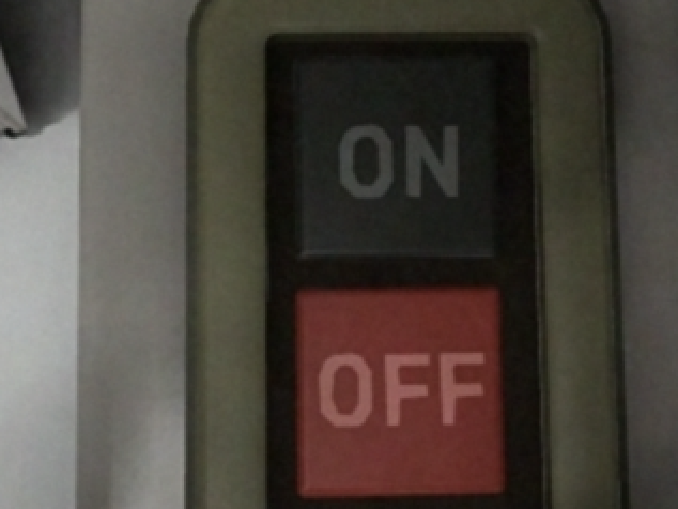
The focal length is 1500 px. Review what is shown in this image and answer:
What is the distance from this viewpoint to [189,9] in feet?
0.402

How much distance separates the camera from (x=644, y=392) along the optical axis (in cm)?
12.1

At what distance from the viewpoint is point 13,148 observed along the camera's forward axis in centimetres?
17.5

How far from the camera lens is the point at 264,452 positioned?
118 millimetres

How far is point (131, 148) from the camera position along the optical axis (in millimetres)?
122

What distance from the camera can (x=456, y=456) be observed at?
0.391 feet

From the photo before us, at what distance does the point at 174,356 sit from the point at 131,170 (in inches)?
0.60

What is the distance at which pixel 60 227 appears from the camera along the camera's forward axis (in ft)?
0.572

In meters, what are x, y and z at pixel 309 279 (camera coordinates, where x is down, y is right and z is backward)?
(0.002, -0.002, -0.121)

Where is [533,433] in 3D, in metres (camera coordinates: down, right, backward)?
(0.014, 0.016, -0.120)

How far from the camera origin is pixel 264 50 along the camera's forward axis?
0.394 ft
